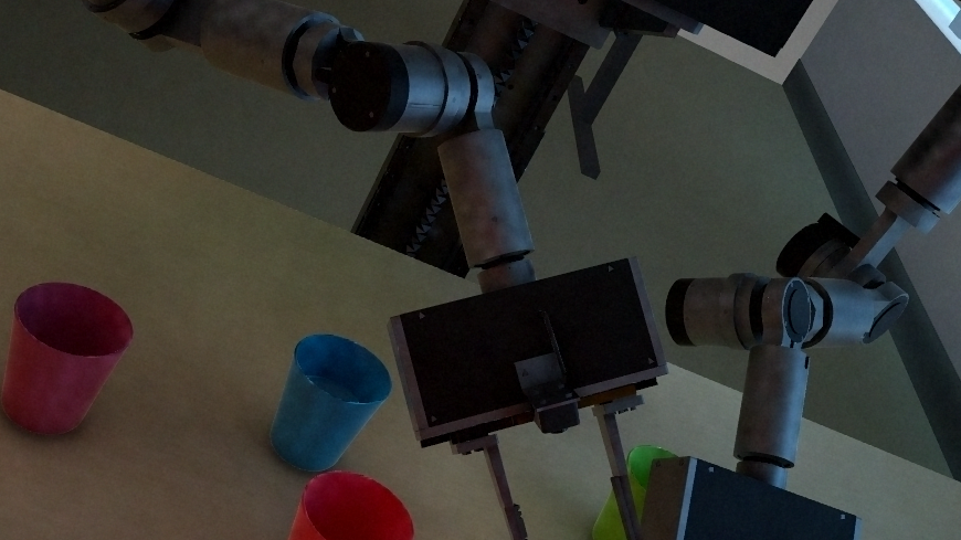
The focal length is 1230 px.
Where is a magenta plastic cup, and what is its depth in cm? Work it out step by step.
Pixel: (67, 368)
Endpoints: (56, 433), (79, 285)
Apparent size = √((79 - 56)² + (433 - 285)²) = 150 px
Actual size ≈ 10.1 cm
Distance from the camera = focal length · actual size / apparent size = 1230 · 10.1 / 150 = 82.8 cm
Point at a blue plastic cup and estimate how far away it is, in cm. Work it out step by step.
Pixel: (319, 391)
Endpoints: (309, 470), (352, 341)
Apparent size = √((352 - 309)² + (470 - 341)²) = 136 px
Actual size ≈ 10.2 cm
Distance from the camera = focal length · actual size / apparent size = 1230 · 10.2 / 136 = 92.2 cm
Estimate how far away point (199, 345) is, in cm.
98.5
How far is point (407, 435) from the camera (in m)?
1.014
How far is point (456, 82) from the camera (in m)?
0.754
